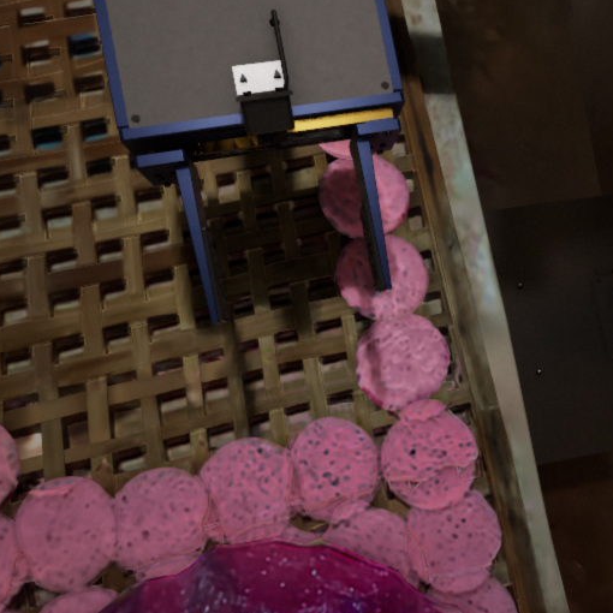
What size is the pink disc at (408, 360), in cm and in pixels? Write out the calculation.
Physical span: about 8.4 cm
Endpoints: (355, 372), (449, 352)
Apparent span = sqrt((449 - 355)^2 + (372 - 352)^2) = 96 px
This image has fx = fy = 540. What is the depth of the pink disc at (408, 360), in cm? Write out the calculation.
Depth = focal length * physical span / apparent span = 540 * 8.4 / 96 = 47.2 cm
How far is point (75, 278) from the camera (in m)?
0.459
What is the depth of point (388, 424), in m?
0.457
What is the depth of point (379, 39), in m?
0.303
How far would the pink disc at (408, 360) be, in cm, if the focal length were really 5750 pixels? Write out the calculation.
Depth = focal length * physical span / apparent span = 5750 * 8.4 / 96 = 503.1 cm
